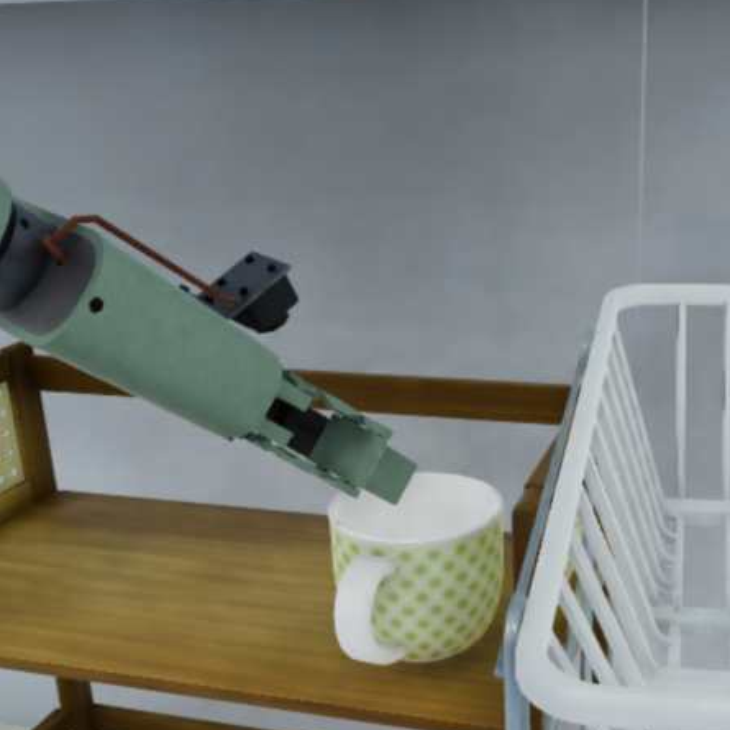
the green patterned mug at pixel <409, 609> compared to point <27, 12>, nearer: The green patterned mug at pixel <409, 609>.
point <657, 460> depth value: 72 cm.
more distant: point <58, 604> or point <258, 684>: Point <58, 604>.
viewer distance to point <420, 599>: 50 cm.
